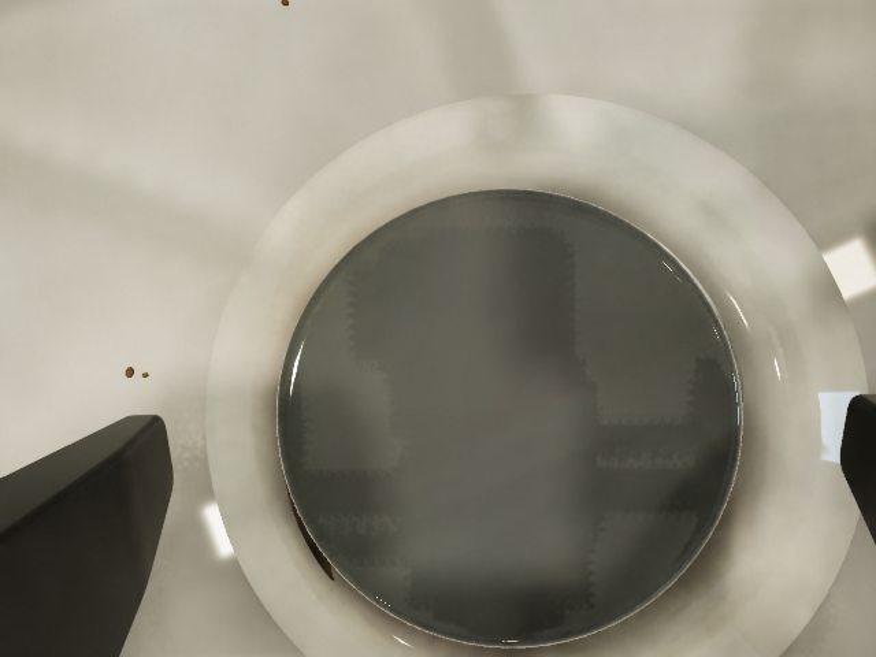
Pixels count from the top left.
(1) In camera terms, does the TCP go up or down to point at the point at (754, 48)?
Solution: Up
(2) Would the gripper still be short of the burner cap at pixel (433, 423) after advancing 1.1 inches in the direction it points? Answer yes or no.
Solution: No
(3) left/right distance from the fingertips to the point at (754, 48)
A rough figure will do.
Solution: 2 inches right
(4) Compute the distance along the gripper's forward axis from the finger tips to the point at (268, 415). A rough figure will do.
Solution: 1 inch
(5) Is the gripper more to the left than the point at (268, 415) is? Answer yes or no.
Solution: No
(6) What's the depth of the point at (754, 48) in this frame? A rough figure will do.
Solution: 6 inches
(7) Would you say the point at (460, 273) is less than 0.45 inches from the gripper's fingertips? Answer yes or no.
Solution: No
